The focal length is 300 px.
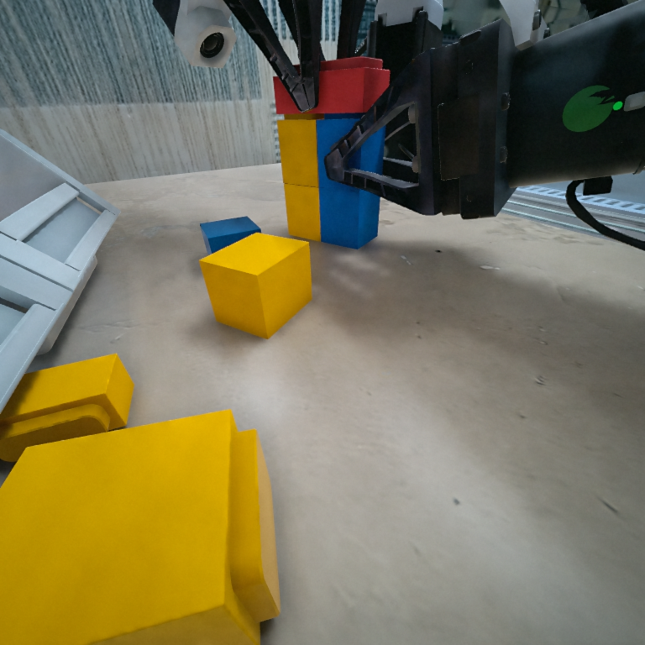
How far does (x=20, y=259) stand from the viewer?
104 mm

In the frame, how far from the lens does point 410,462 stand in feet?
0.282

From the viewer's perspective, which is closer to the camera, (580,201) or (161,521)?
(161,521)

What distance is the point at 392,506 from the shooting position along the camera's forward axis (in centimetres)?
7.7

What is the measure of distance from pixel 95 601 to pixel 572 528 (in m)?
0.096

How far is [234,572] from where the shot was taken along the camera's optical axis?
0.144ft

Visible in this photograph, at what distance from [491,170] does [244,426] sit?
133mm

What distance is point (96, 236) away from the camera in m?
0.154

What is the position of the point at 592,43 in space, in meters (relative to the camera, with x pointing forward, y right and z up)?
(0.107, 0.097, 0.100)

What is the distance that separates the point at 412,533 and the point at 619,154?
15.5 cm

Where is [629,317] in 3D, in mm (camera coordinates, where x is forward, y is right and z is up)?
(140, 143, 3)

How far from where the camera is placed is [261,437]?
9.4cm

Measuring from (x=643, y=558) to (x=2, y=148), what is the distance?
0.982ft

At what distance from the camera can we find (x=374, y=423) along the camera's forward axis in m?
0.097

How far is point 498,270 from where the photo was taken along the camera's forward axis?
182mm

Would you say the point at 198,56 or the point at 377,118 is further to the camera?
the point at 198,56
